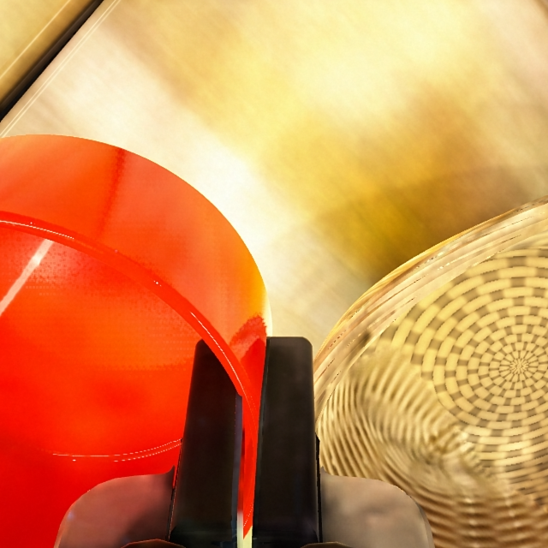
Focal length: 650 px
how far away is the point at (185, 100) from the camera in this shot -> 20.0 cm
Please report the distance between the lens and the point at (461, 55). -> 20.0 cm
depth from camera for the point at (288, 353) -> 9.2 cm
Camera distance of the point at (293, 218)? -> 22.0 cm
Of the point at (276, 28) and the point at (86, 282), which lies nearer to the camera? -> The point at (86, 282)
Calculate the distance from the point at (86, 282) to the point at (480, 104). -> 14.8 cm
